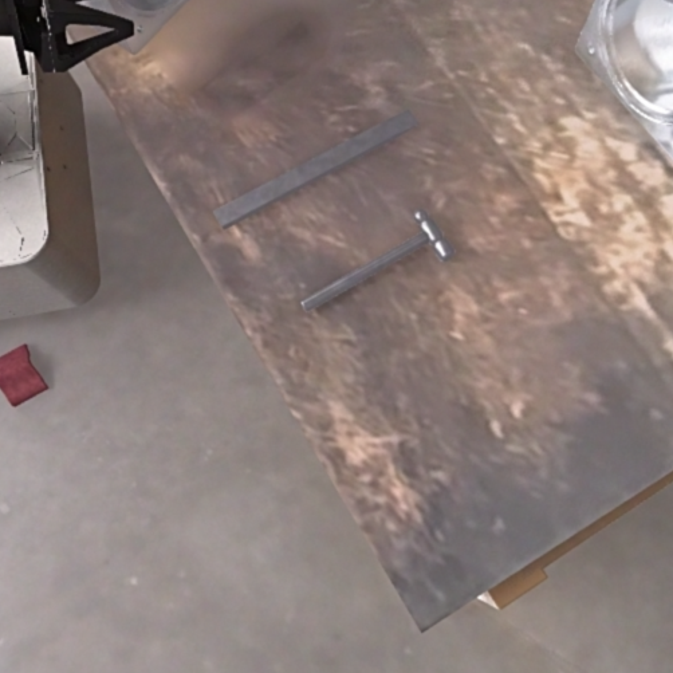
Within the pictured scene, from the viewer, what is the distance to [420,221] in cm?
71.4

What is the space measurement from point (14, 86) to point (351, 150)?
704 millimetres

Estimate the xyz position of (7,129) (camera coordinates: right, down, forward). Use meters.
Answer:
(-0.530, -0.333, 1.115)

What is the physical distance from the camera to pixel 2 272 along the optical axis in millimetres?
1057

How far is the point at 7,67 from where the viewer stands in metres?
1.155

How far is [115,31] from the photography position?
2.073 ft

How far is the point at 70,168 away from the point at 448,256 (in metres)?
0.804

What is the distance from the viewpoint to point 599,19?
716 mm

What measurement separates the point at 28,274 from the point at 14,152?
0.661 feet

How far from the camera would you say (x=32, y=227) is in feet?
3.465

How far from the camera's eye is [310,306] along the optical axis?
2.273 ft

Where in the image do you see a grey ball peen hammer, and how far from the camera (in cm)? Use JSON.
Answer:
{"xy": [394, 254], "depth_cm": 70.1}

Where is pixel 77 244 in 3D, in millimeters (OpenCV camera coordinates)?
(-440, -154, 1151)

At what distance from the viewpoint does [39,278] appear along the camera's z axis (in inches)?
43.02

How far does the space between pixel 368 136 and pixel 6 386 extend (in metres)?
0.848

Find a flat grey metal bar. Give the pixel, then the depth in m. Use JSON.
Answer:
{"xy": [278, 184], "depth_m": 0.746}
